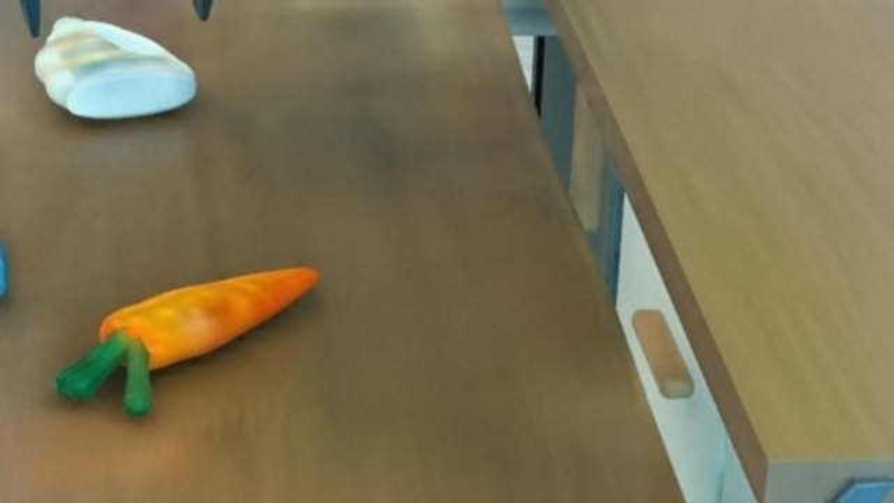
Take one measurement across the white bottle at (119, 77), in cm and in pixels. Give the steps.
Real span ≈ 7.4 cm
Edge pixels: (39, 51), (188, 101)
Span in the image = sqrt((188 - 39)^2 + (101 - 51)^2) = 157 px
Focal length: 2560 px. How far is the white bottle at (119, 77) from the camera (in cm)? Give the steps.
Depth = focal length * real span / span in the image = 2560 * 7.4 / 157 = 120.7 cm
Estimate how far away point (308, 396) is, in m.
0.909
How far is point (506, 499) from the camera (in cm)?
84.7
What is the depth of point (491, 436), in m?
0.887
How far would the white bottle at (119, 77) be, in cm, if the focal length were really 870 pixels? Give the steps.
Depth = focal length * real span / span in the image = 870 * 7.4 / 157 = 41.0 cm
